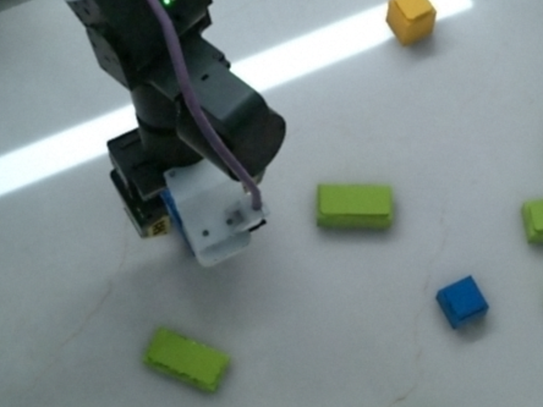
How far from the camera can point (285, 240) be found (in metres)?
1.247

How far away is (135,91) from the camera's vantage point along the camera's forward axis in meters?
1.055

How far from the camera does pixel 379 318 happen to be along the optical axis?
122.1 centimetres

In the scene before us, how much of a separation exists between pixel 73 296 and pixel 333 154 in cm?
25.4

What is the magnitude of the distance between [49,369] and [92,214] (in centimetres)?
13.9

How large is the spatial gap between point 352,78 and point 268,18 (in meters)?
0.097

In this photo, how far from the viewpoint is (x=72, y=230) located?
1247mm

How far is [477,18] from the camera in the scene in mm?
1335

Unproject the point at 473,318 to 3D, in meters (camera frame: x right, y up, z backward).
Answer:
(0.168, -0.095, -1.214)

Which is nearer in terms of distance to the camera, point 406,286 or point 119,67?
point 119,67

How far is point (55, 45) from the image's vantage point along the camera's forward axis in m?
1.316

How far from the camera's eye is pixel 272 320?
3.998ft

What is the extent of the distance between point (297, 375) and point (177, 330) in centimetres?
10.6

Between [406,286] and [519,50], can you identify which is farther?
[519,50]

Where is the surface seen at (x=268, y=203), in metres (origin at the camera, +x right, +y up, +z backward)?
(-0.003, 0.000, -1.260)

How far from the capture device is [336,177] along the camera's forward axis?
1.270m

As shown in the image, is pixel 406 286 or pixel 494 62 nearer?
pixel 406 286
